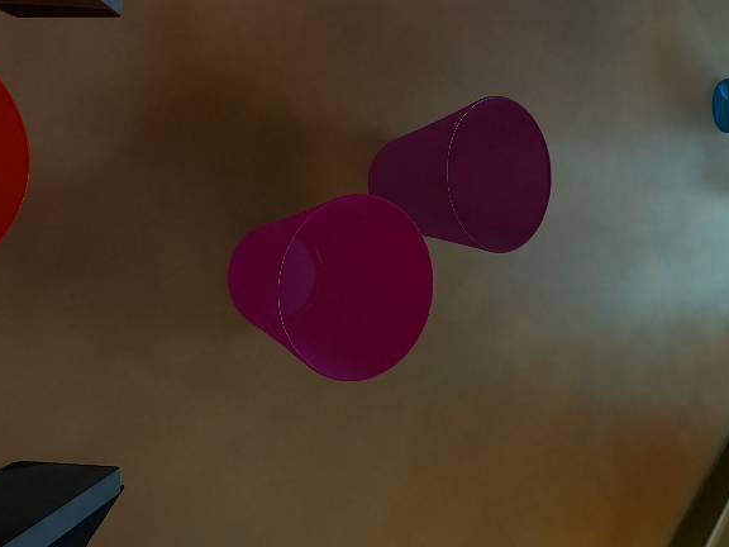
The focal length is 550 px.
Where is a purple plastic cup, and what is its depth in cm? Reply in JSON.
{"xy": [482, 170], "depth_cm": 33.6}
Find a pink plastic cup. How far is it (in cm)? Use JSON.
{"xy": [360, 269], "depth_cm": 29.2}
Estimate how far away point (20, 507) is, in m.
0.112
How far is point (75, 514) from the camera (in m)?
0.117
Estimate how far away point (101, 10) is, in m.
0.126
